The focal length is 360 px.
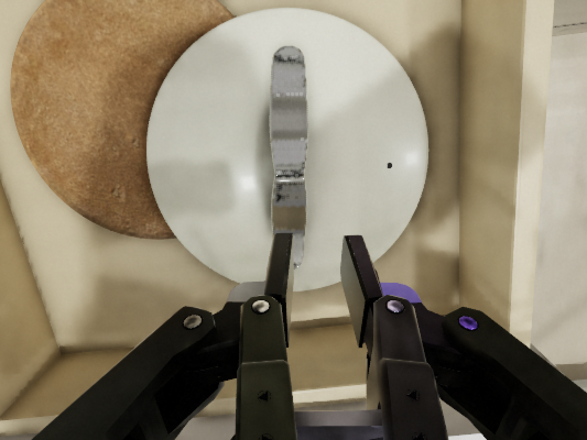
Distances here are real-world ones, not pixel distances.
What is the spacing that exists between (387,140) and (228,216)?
5.01 inches

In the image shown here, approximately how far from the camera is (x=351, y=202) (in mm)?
265

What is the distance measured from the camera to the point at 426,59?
25.2cm

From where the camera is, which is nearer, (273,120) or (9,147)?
(273,120)

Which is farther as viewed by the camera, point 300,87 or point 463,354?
point 300,87

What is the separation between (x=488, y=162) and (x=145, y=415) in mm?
232

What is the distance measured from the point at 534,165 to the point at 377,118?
10.0 centimetres

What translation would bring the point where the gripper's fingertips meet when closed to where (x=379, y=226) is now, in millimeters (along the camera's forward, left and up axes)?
(125, -56, 9)

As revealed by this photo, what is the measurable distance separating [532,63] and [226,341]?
0.665 feet

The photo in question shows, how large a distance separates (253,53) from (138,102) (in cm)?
9.1

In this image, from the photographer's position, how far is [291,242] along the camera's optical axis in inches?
5.27

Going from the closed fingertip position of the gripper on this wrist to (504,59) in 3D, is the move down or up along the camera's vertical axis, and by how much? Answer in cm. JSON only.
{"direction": "up", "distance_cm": 10.4}

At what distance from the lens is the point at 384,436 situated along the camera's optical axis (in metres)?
0.07

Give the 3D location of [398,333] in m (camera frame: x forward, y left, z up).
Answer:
(0.094, -0.028, -0.030)

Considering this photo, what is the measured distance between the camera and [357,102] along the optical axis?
24.6cm

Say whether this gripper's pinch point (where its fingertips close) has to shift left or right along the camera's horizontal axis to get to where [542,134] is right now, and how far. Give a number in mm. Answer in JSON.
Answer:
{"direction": "right", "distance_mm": 127}

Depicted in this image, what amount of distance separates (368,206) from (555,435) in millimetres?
199

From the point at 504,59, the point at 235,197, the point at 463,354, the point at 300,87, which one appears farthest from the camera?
the point at 235,197

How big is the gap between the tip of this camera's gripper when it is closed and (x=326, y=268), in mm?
137

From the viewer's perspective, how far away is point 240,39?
0.23 metres

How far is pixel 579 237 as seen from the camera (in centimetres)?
108.1

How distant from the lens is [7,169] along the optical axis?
0.28 meters

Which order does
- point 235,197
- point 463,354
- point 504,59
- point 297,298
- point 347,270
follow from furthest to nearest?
point 297,298, point 235,197, point 504,59, point 347,270, point 463,354

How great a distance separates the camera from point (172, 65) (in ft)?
0.82

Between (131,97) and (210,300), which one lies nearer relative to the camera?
(131,97)

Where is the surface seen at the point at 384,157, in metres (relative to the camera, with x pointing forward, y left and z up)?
(0.257, -0.066, 0.045)

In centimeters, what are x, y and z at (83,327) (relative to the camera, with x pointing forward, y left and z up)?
(31.2, 18.2, -9.3)
